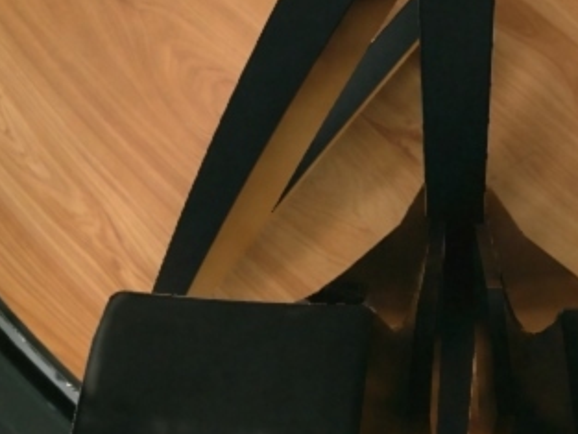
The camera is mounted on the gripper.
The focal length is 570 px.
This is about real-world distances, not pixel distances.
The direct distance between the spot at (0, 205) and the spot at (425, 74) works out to 25.7 centimetres.
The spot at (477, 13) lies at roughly 7.8 centimetres from the camera.
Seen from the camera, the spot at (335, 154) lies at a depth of 22.0 centimetres.
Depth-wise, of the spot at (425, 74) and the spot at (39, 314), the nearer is the spot at (425, 74).
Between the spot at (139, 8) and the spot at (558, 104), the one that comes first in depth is the spot at (558, 104).
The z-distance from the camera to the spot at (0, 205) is 27.6 centimetres.
